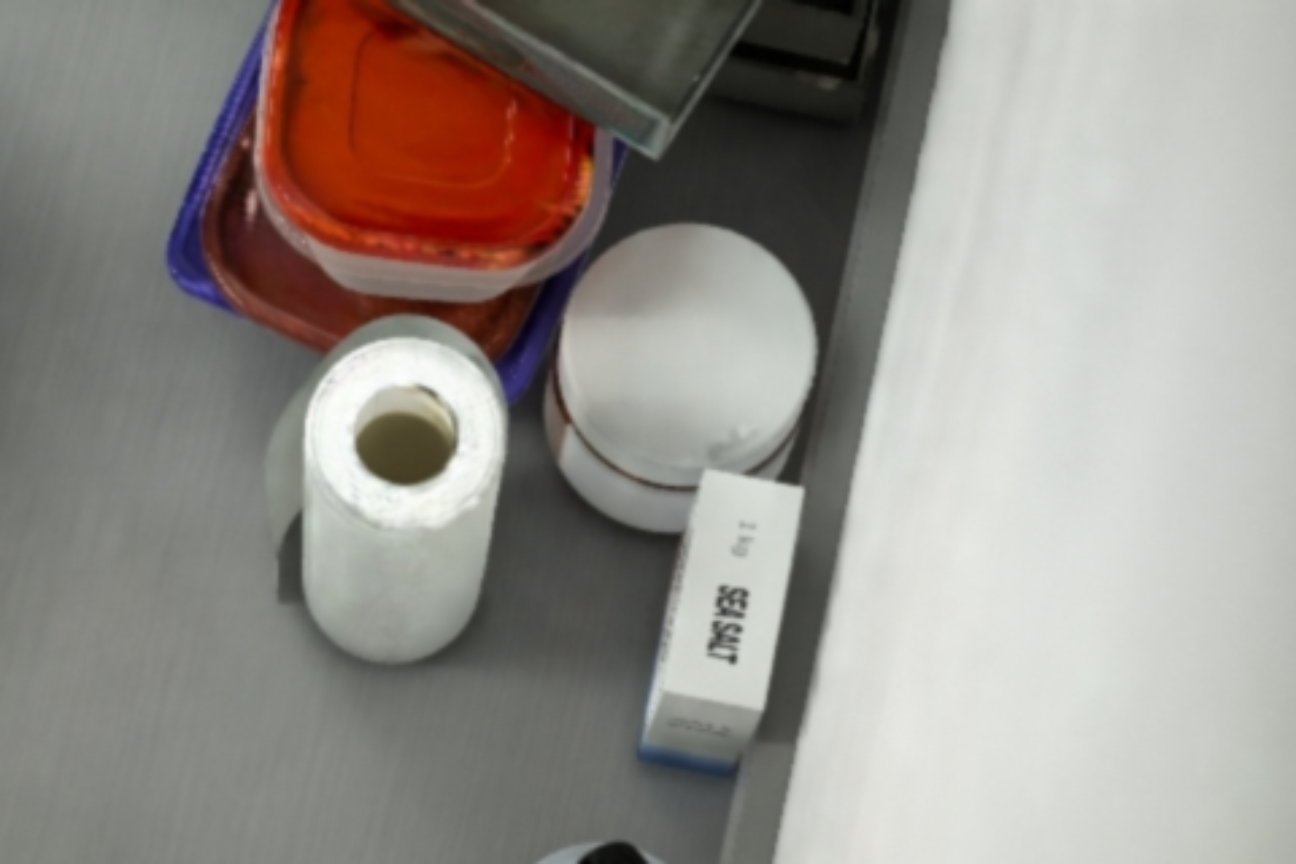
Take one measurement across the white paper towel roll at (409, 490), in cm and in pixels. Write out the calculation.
Actual size ≈ 10.3 cm
Endpoints: (265, 465), (493, 505)
Size in the image = √((493 - 265)² + (505 - 465)²) = 231 px
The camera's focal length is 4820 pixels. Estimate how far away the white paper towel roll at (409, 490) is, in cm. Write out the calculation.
Distance from the camera = focal length × actual size / size in the image = 4820 × 10.3 / 231 = 214.9 cm
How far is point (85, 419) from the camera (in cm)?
228.2
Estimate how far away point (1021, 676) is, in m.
1.259
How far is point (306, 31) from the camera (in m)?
2.129
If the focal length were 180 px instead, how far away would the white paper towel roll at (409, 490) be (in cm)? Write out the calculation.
Distance from the camera = focal length × actual size / size in the image = 180 × 10.3 / 231 = 8.0 cm
